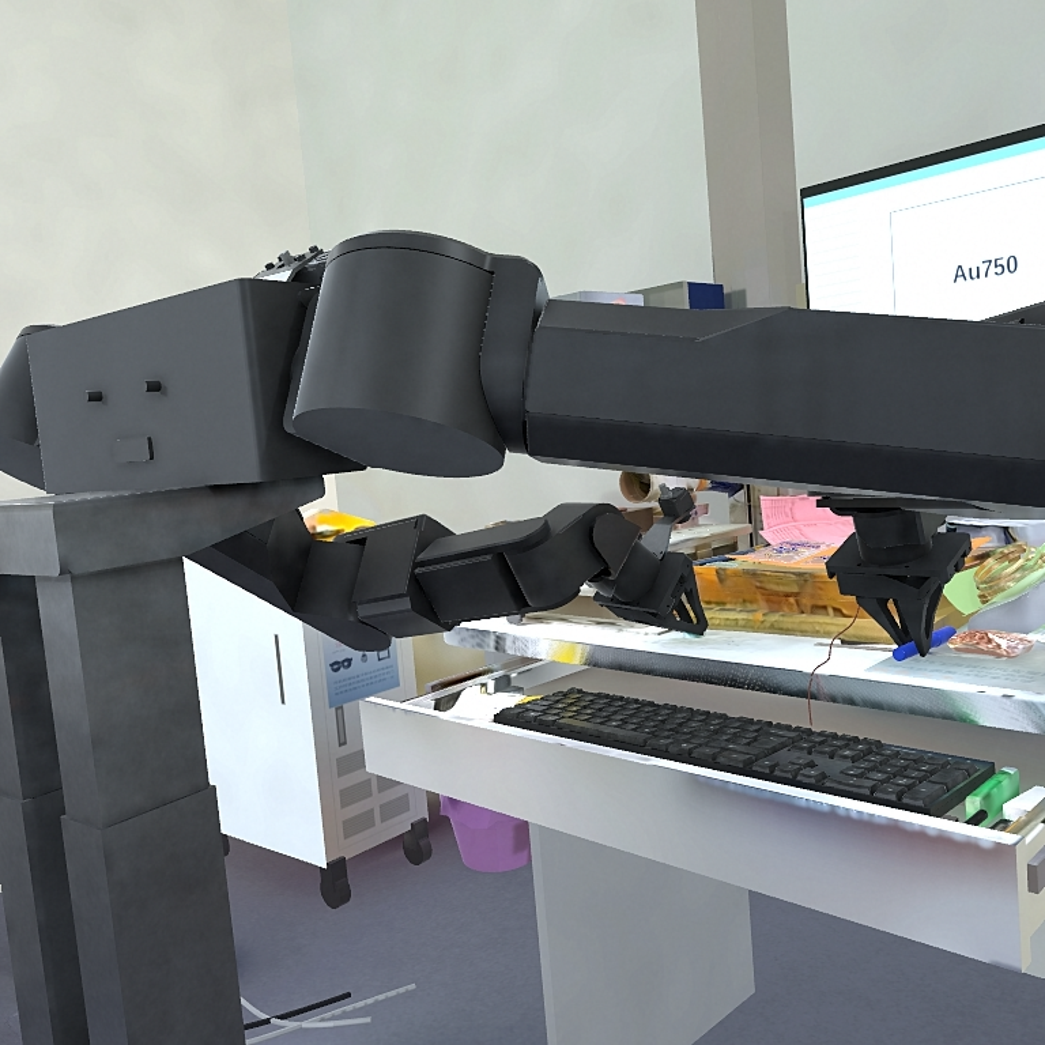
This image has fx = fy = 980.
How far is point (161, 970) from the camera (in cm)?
57.4
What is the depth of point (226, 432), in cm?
57.8
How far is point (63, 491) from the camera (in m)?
0.704
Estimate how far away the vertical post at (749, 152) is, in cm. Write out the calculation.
Physical size ≈ 11.6 cm
Endpoints: (705, 156), (794, 150)
Size in pixels = √((794 - 705)² + (156 - 150)²) = 89 px
Distance from the camera = focal length × physical size / size in pixels = 980 × 11.6 / 89 = 127.7 cm
